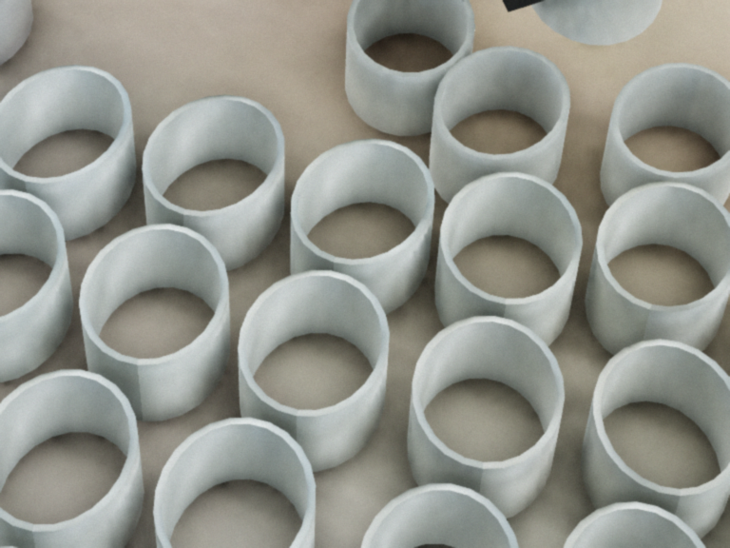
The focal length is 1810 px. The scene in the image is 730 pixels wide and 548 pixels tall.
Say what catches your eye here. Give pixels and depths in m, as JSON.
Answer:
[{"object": "rings", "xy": [162, 398], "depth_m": 0.337}, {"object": "ring", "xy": [389, 171], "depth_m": 0.372}]

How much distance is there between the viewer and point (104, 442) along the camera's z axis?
0.339 meters

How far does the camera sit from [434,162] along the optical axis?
1.242 feet

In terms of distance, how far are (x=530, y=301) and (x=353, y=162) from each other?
0.171 feet

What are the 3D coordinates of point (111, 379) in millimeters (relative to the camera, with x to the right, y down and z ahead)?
(-47, 19, 335)

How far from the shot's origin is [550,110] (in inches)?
15.33

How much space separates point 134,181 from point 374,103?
5.4 cm

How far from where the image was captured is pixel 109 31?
41.1 cm

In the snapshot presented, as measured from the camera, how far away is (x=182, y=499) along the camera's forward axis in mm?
326

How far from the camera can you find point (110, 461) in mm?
336

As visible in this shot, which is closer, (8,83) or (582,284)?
(582,284)

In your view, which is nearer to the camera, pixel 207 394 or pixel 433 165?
pixel 207 394

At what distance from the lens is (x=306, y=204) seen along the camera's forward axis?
36.5 cm

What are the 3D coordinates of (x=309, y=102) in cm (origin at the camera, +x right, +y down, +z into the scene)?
(-1.2, -3.8, 39.9)

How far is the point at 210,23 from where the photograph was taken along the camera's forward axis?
1.360 feet

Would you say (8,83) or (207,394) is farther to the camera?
(8,83)

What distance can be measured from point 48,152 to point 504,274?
0.101m

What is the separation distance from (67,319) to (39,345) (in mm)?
10
